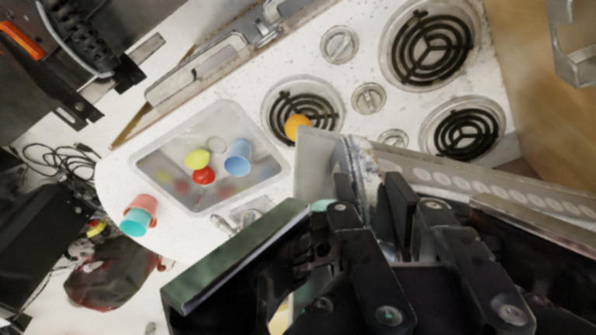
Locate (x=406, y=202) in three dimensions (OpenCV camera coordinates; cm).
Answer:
(4.4, 1.4, 13.1)

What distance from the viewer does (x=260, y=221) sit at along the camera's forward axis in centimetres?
10.6

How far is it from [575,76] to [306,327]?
0.258 metres

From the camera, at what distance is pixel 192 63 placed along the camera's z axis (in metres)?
0.595

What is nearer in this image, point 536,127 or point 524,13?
point 524,13

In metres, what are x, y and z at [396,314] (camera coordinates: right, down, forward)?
(0.020, 0.030, 0.066)

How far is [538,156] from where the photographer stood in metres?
0.474

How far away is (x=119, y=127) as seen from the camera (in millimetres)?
1197

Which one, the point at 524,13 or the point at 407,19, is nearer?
the point at 524,13

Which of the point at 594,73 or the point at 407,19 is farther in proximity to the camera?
the point at 407,19

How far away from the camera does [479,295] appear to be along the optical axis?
0.071 meters

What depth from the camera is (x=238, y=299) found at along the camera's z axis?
82mm

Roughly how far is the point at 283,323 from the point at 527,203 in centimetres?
32.9

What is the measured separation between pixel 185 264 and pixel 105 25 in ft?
5.432

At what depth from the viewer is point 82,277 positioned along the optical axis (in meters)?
1.369

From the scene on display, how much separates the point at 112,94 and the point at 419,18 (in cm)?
106.7

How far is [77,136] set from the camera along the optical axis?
122.7cm
